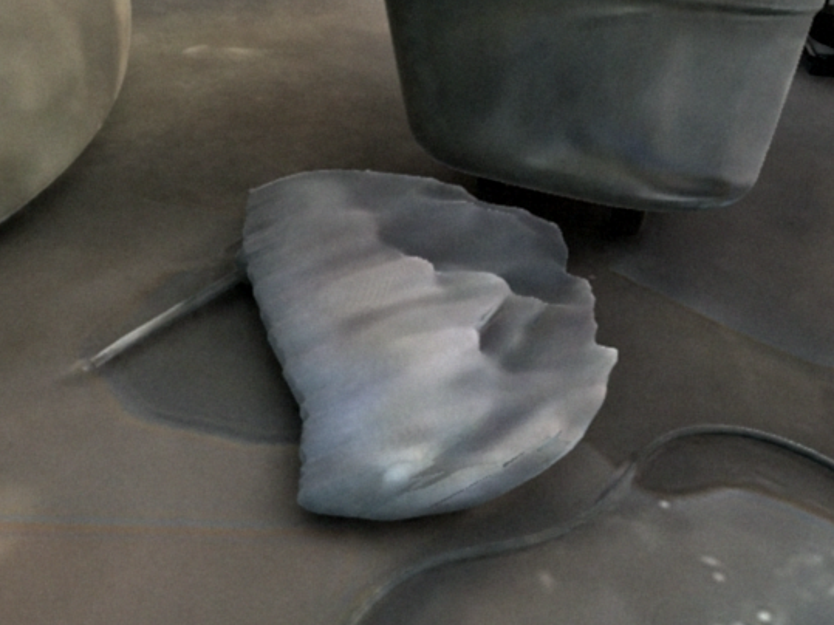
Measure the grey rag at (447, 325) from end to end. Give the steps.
Actual size ~ 9.7 cm
Edge pixels: (281, 363), (591, 293)
Size in the image = sqrt((591 - 281)**2 + (363 - 293)**2) = 318 px
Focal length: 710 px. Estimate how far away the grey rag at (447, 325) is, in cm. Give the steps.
Distance from the camera = focal length * actual size / size in the image = 710 * 9.7 / 318 = 21.7 cm
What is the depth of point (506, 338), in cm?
20.2
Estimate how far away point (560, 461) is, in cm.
21.6
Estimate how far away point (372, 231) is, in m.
0.233
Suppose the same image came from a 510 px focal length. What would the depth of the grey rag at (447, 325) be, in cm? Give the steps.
Distance from the camera = focal length * actual size / size in the image = 510 * 9.7 / 318 = 15.6 cm
